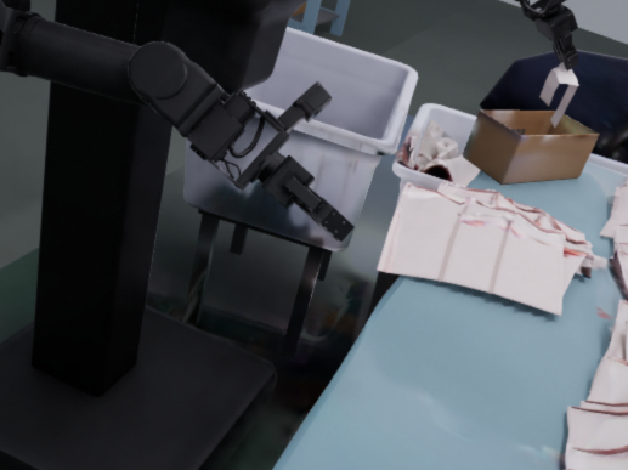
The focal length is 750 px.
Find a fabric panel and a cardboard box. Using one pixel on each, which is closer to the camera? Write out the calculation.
Fabric panel: at (428, 250), depth ≈ 119.6 cm
Cardboard box: at (567, 151), depth ≈ 165.4 cm
Comparison: 119.6 < 165.4
Answer: fabric panel
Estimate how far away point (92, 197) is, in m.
1.388
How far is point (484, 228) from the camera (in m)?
1.254
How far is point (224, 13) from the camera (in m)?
1.133
